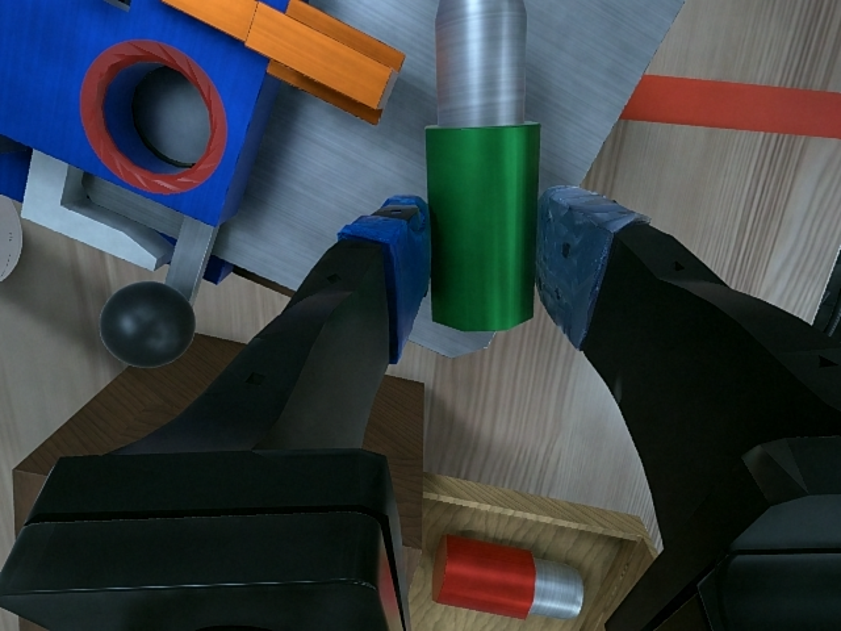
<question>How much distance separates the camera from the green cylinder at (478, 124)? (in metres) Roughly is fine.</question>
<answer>0.10 m</answer>
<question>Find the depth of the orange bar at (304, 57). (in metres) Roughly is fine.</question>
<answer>0.10 m</answer>
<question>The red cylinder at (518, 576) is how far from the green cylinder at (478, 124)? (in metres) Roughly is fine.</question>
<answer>0.20 m</answer>
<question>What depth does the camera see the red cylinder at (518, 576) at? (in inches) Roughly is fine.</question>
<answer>9 in</answer>
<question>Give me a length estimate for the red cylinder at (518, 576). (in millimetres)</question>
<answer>66 mm</answer>
